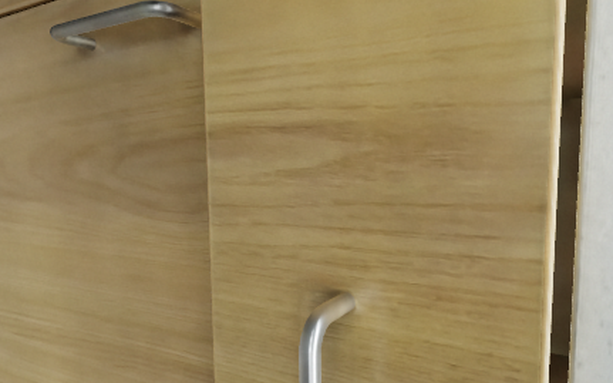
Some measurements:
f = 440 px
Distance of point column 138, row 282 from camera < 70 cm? Yep.
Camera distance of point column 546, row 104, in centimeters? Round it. Somewhere near 13 cm.
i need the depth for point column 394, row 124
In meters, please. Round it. 0.16 m.
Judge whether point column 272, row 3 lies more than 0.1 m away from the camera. Yep.
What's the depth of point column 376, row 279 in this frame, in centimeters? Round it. About 17 cm.
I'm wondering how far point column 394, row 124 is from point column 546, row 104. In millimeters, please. About 51 mm, straight-line.
